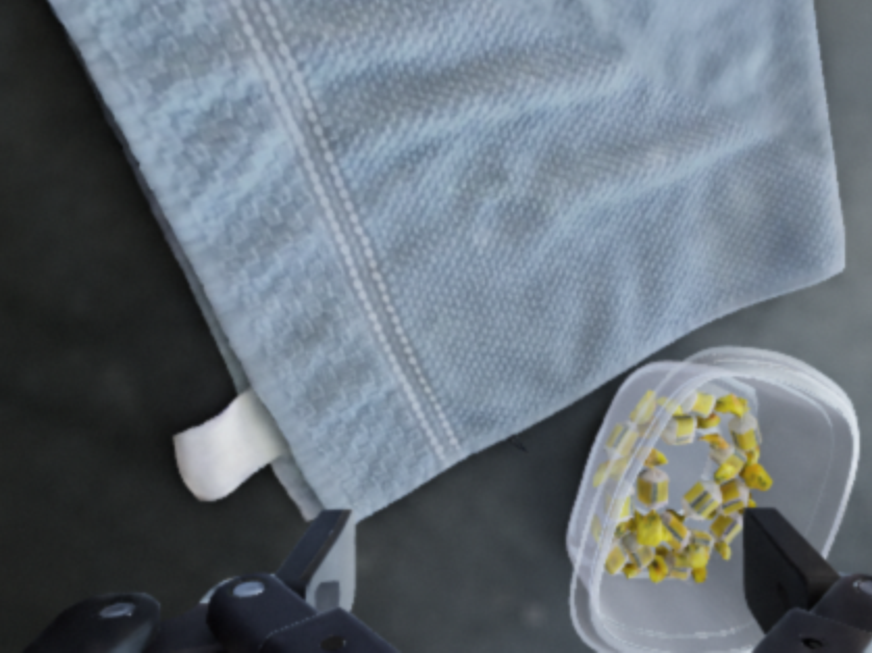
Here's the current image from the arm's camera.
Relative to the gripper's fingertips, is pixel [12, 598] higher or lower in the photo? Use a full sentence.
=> In the photo, pixel [12, 598] appears lower than the gripper's fingertips.
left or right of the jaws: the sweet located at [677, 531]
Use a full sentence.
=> To reach the sweet located at [677, 531], the hand has to go right.
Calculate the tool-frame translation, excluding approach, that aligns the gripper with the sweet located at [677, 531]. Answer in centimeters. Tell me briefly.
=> Shift 9.0 centimeters right and 10.1 centimeters down.
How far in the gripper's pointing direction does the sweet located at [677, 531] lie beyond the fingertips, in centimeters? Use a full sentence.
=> The approach depth from the fingertips to the sweet located at [677, 531] is about 24.6 centimeters.
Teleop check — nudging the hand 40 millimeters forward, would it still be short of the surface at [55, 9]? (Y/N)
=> Y
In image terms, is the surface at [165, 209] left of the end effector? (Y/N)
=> Y
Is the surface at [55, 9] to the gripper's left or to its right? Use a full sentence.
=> The side of the gripper that the surface at [55, 9] is on is the left.
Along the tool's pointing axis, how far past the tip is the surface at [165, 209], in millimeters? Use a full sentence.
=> The gripper's remaining advance to be level with the surface at [165, 209] is 95 millimeters.
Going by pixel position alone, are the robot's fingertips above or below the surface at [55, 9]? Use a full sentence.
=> The robot's fingertips appear below the surface at [55, 9] in the 2D image.
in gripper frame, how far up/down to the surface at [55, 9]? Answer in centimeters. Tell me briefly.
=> Go 14.6 centimeters up.
